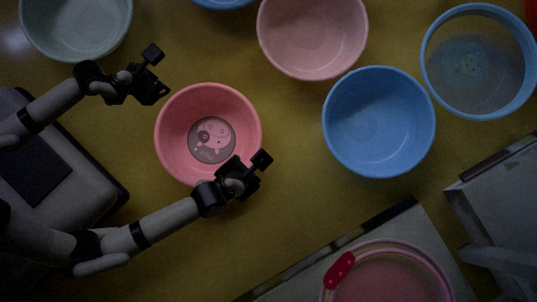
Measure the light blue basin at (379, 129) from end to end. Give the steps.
True size ≈ 34.8 cm
Edge pixels: (321, 122), (436, 122)
Size in pixels = 436 - 321 = 115 px
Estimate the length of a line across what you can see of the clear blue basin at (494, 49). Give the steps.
True size ≈ 37.2 cm
Edge pixels: (478, 2), (478, 120)
Size in pixels = 120 - 2 = 118 px
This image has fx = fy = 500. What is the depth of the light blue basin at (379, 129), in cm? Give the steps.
Depth = focal length × true size / size in pixels = 500 × 34.8 / 115 = 151.3 cm
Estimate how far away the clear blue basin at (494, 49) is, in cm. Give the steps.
Depth = focal length × true size / size in pixels = 500 × 37.2 / 118 = 157.6 cm
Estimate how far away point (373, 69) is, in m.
1.544
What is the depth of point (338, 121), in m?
1.644
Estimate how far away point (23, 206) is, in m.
1.392
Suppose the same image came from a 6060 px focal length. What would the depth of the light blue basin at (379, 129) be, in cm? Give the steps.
Depth = focal length × true size / size in pixels = 6060 × 34.8 / 115 = 1833.8 cm
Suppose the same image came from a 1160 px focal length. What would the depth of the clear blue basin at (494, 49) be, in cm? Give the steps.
Depth = focal length × true size / size in pixels = 1160 × 37.2 / 118 = 365.7 cm
